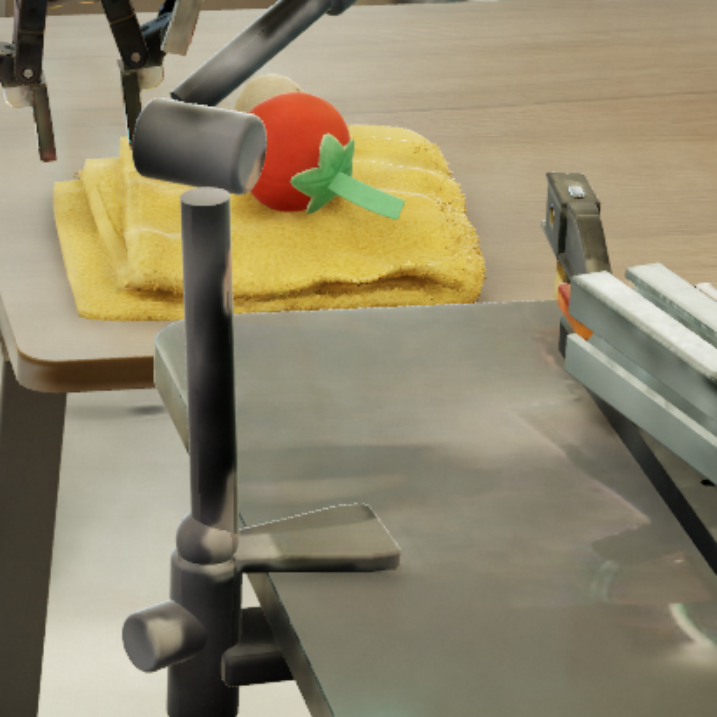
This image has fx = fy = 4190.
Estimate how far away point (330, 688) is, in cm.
138.4
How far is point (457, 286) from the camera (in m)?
1.85
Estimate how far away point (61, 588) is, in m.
3.15
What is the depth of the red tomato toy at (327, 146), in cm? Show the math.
Actual size ≈ 4.6 cm
Opposite edges: (324, 205), (330, 103)
Size in the image = √((330 − 324)² + (205 − 103)²) = 102 px
Depth = focal length × actual size / size in the image = 4190 × 4.6 / 102 = 189.0 cm
